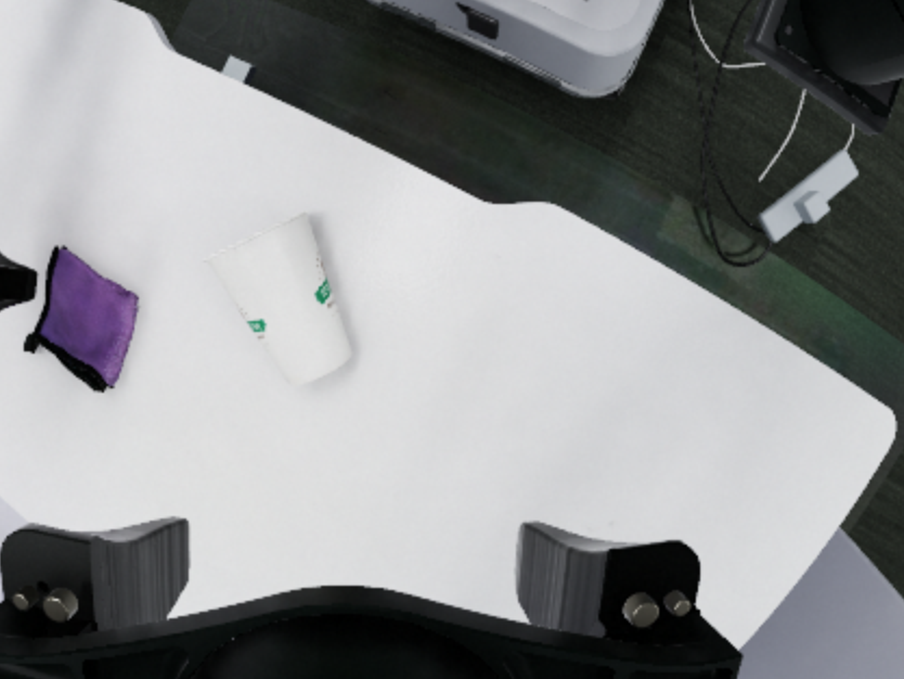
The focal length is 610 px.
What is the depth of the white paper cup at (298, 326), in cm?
45.5
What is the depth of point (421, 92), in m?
1.20
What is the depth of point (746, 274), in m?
1.07
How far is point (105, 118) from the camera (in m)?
0.54
